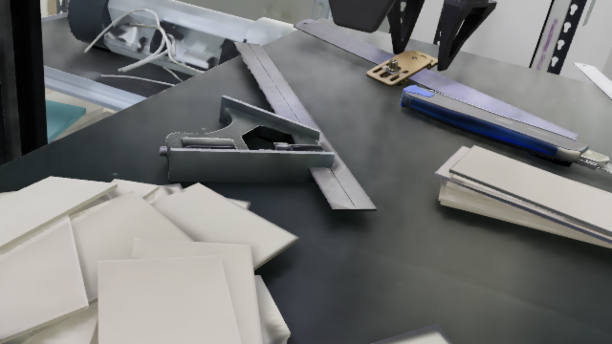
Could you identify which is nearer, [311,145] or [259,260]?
[259,260]

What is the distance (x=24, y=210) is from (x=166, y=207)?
2.49 inches

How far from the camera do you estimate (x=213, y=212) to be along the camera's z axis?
286 mm

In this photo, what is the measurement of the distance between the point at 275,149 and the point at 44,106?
386mm

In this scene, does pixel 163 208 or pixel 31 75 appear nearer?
pixel 163 208

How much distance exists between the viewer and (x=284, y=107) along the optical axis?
1.415 ft

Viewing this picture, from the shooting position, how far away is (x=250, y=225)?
28.2cm

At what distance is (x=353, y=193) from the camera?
329mm

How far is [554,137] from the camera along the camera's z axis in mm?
445

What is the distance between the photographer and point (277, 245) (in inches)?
10.64

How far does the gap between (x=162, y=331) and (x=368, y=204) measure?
0.149 meters

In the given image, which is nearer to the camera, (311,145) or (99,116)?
(311,145)

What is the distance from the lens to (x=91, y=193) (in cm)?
26.1

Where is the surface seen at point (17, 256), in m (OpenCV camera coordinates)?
(-0.109, 0.032, 0.219)

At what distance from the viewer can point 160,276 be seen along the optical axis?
227 millimetres

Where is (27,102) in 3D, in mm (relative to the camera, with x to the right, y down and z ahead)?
(-298, -74, 619)

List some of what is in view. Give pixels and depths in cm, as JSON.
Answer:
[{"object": "offcut", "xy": [49, 208], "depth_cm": 24.8}, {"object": "combination square", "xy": [220, 162], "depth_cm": 33.1}, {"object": "long cardboard strip", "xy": [522, 182], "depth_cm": 35.0}]

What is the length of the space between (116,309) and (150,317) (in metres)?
0.013
